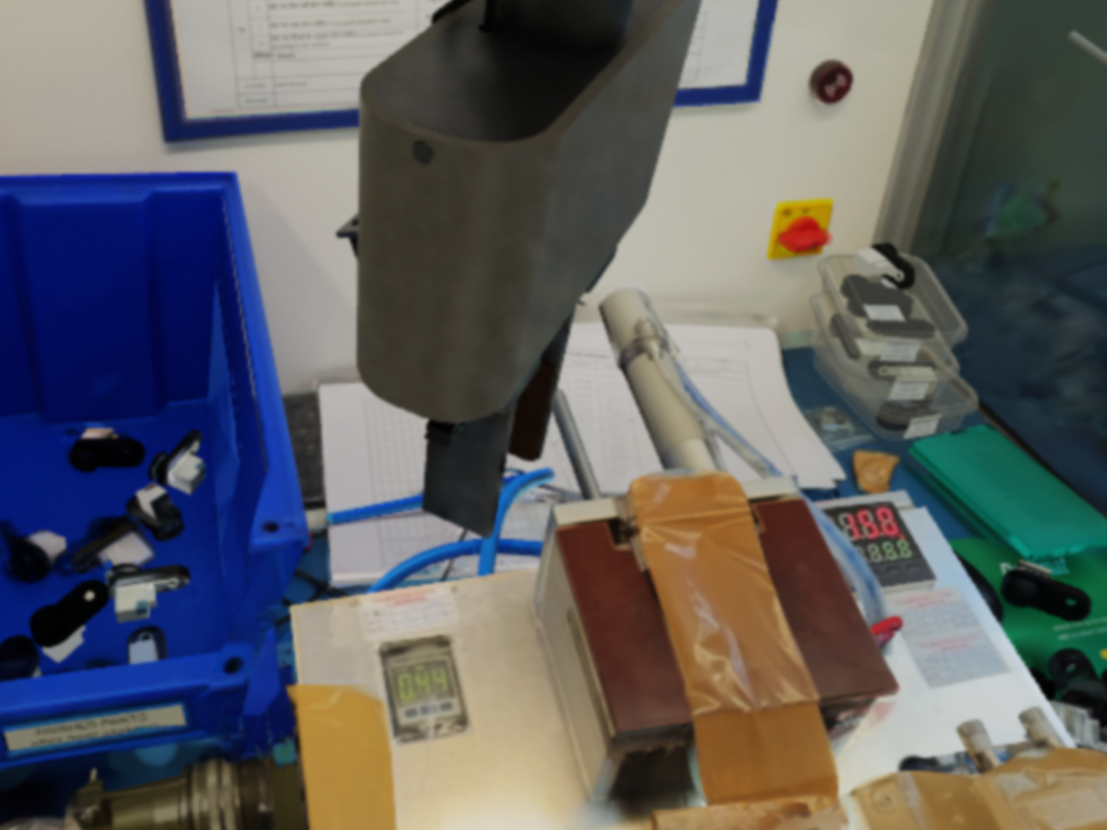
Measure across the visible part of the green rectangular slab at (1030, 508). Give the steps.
Physical size ≈ 13.2 cm
Edges: (945, 432), (1078, 552)
Apparent size = √((1078 − 945)² + (552 − 432)²) = 179 px
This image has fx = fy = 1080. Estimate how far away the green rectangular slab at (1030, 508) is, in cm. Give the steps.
Distance from the camera = focal length × physical size / apparent size = 1080 × 13.2 / 179 = 79.6 cm
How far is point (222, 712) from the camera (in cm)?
55.2
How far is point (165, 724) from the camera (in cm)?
54.4
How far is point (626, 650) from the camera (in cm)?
39.7
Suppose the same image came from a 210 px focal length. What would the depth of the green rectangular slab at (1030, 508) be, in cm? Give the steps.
Distance from the camera = focal length × physical size / apparent size = 210 × 13.2 / 179 = 15.5 cm
